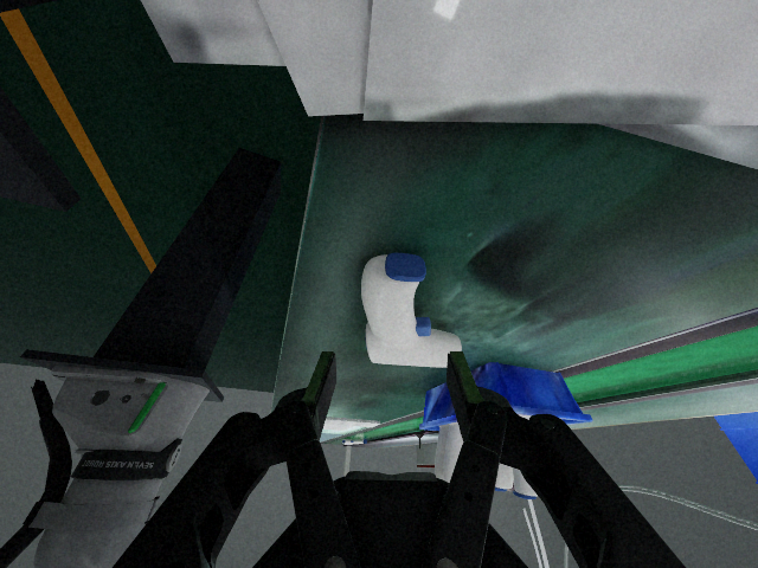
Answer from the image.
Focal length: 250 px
* **required lateral move for the surface at 701,342:** right
* **fingertip centering move for the thermometer near 389,290:** left by 0.00 metres; up by 0.04 metres
* **the surface at 524,378 position wrt fingertips:** right by 0.17 metres; down by 0.13 metres; forward by 0.14 metres
* **lateral and vertical TCP move to the surface at 397,305:** right by 0.00 metres; up by 0.03 metres
